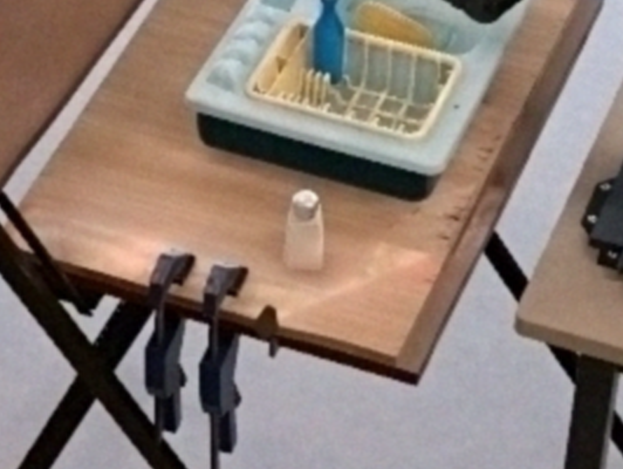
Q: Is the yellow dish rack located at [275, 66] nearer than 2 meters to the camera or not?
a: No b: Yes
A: a
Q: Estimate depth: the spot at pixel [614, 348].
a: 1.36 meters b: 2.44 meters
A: b
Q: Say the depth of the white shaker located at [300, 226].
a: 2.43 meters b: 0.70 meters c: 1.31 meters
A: a
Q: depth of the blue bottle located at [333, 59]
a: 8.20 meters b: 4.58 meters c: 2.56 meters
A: c
